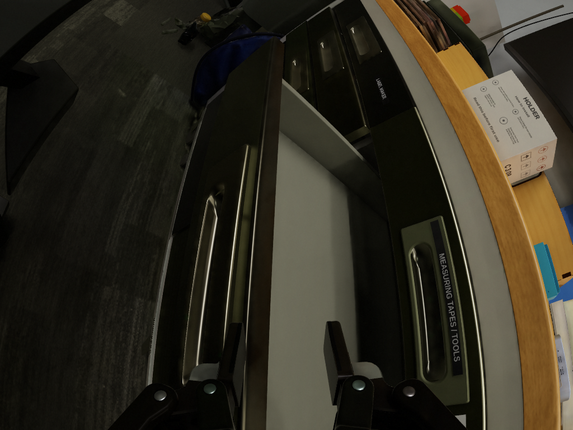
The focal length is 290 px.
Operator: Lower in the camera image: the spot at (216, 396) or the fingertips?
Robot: the spot at (216, 396)
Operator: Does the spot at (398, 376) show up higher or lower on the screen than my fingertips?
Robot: lower
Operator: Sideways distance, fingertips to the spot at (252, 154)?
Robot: left 0.9 inches
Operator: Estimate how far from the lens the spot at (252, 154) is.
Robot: 8.4 inches
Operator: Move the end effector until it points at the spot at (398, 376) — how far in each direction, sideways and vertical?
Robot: right 7.9 inches / down 12.3 inches
